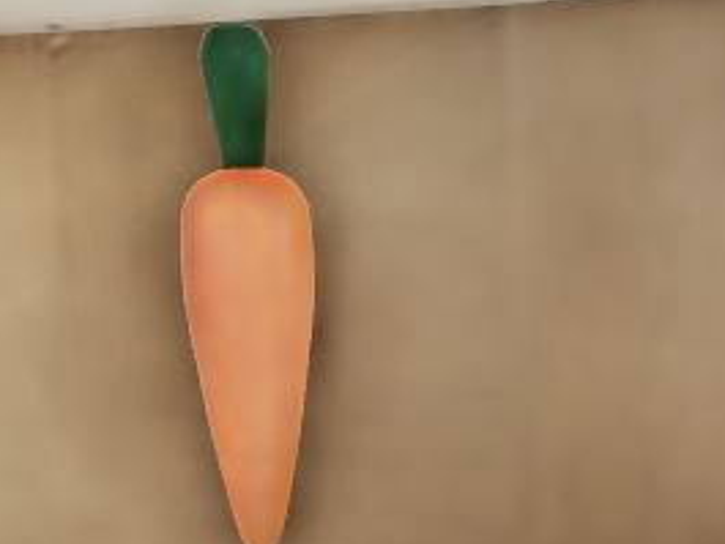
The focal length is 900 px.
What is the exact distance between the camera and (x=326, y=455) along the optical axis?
222 mm

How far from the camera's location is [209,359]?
199 mm

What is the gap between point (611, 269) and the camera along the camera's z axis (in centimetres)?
21.5

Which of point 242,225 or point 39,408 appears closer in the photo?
point 242,225

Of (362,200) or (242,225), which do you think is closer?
(242,225)

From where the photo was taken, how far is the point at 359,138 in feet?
0.732

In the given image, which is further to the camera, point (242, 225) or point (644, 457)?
point (644, 457)

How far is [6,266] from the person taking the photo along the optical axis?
22.7cm

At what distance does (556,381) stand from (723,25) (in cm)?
9.4

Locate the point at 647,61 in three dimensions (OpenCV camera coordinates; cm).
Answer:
(6.8, -5.0, 21.3)

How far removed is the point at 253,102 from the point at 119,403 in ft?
0.272

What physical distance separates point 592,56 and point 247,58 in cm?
8.3

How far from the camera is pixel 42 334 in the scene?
22.7cm

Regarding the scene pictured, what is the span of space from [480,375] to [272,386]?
53 millimetres

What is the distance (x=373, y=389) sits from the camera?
0.222m

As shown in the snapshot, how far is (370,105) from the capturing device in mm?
223

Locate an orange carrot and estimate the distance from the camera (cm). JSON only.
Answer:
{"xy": [269, 258], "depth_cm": 19.3}

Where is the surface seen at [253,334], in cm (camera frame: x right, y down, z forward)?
(-2.3, 1.4, 19.5)
